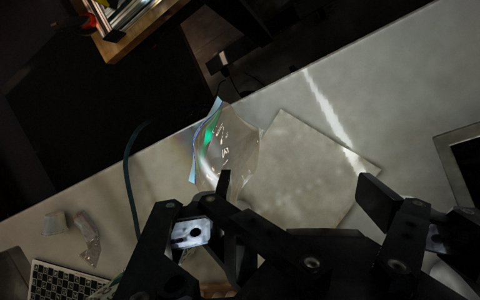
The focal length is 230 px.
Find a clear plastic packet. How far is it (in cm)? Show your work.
Position in the image: (78, 220)
Opposite edges: (82, 208), (92, 267)
Apparent span = sqrt((92 - 82)^2 + (267 - 208)^2) = 60 px
Actual span: about 13.8 cm
Distance = focal length * actual span / apparent span = 230 * 13.8 / 60 = 52.9 cm
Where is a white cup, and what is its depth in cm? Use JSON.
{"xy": [54, 228], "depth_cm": 54.0}
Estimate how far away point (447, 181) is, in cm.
30.1
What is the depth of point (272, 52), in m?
1.148
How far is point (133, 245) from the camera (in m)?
0.521
